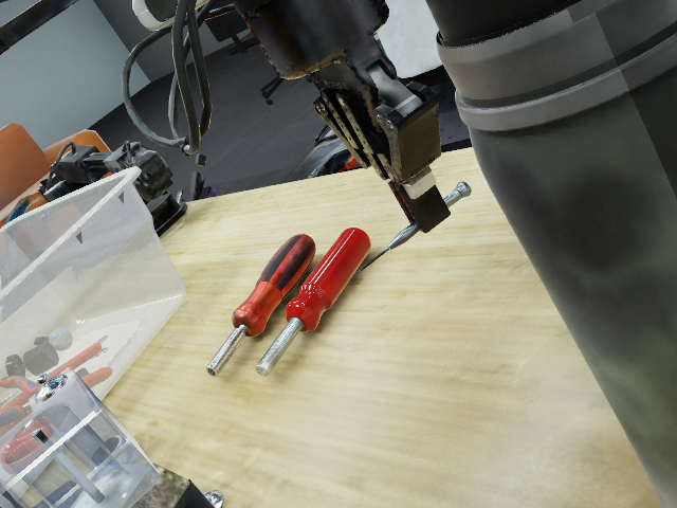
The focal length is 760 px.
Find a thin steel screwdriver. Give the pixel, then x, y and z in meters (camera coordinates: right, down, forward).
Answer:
(402, 238), at (0.040, -0.010, 0.478)

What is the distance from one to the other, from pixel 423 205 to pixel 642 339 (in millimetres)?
272

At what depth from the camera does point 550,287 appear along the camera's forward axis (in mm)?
223

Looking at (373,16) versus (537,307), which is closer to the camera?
(373,16)

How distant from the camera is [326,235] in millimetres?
722

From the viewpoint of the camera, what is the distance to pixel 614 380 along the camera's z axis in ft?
0.748

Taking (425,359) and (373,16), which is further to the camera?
(425,359)

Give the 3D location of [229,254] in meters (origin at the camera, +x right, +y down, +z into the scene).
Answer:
(-0.120, 0.001, 0.830)

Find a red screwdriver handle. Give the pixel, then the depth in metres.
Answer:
(274, 290), 0.630 metres

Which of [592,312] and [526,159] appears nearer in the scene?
[526,159]

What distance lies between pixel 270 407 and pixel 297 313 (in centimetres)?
7.7

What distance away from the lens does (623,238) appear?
0.616 ft

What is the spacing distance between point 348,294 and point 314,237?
5.90 inches

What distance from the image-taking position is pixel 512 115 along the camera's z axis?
185 millimetres

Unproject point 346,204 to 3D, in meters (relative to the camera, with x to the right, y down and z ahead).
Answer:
(0.008, -0.049, 0.760)

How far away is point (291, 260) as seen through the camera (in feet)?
2.127

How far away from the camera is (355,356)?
20.24 inches

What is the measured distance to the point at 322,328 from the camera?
573 millimetres
